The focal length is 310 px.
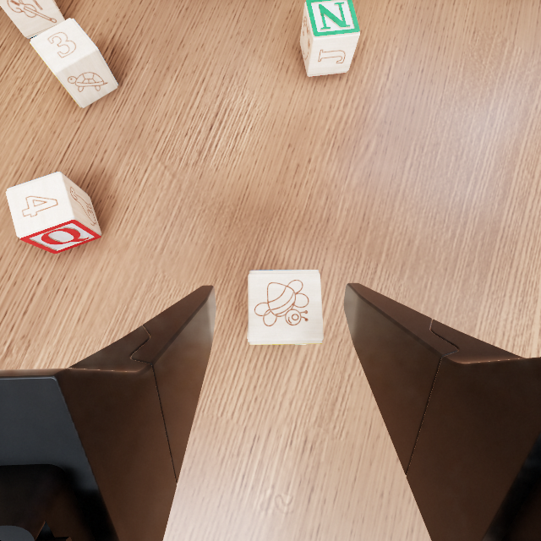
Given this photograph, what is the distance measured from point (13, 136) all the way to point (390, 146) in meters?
0.247

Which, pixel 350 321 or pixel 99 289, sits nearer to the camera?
pixel 350 321

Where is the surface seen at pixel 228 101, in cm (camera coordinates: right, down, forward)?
(-2.9, -11.5, 21.3)

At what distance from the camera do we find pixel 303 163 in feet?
0.670

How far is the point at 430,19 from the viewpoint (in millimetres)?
233

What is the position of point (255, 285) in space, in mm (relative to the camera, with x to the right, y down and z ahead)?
(-6, 6, 125)

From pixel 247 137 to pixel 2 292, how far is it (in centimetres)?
17.5

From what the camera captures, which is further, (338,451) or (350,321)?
(338,451)

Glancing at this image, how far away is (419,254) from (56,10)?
0.290 m

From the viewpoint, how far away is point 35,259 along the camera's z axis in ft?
0.609

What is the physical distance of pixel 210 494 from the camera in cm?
16.1

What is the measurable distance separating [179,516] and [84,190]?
193mm

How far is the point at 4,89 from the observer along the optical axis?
0.211m

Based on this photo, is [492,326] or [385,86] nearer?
[492,326]

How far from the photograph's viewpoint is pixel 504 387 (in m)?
0.048

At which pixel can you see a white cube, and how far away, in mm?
(321, 56), 201 mm

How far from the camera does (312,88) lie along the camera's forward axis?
217 millimetres

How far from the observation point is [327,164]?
20.4 centimetres
